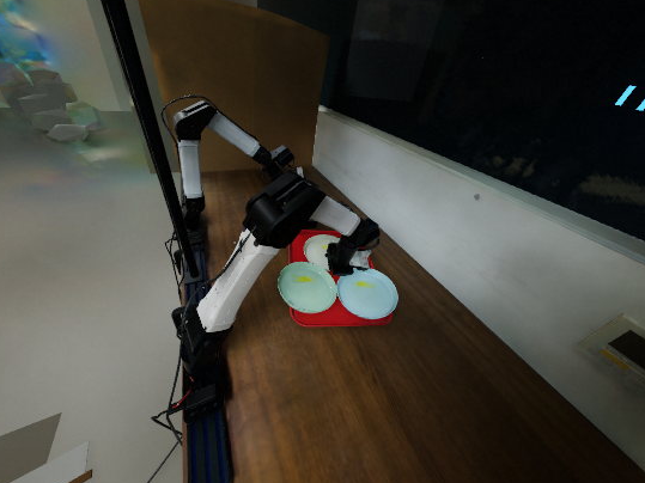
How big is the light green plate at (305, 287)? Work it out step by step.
True size ~ 18.2 cm
Opposite edges: (280, 274), (333, 301)
Size in pixels = sqrt((333 - 280)**2 + (301 - 274)**2) = 59 px
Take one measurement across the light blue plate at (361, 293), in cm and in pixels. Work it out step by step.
True size ~ 18.3 cm
Opposite edges: (337, 293), (396, 293)
Size in pixels = 396 - 337 = 59 px
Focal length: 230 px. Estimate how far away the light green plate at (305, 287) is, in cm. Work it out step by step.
Depth = focal length * true size / size in pixels = 230 * 18.2 / 59 = 70.9 cm
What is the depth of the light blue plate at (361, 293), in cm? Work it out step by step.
Depth = focal length * true size / size in pixels = 230 * 18.3 / 59 = 71.3 cm
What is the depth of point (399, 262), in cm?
86.7
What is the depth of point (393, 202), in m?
0.953
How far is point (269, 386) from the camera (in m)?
0.490
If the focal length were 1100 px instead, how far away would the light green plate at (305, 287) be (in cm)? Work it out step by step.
Depth = focal length * true size / size in pixels = 1100 * 18.2 / 59 = 339.3 cm
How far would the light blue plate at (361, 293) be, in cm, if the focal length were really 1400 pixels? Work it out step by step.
Depth = focal length * true size / size in pixels = 1400 * 18.3 / 59 = 434.2 cm
